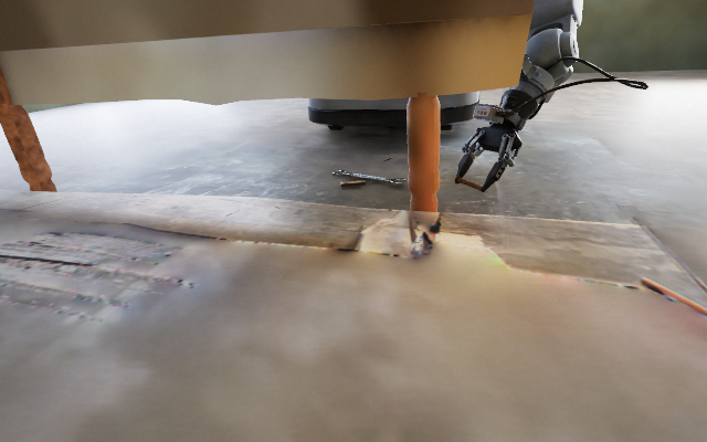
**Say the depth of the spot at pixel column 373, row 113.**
About 127.1 centimetres

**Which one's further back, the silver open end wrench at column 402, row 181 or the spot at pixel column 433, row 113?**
The silver open end wrench at column 402, row 181

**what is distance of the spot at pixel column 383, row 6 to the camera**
About 60.9 centimetres

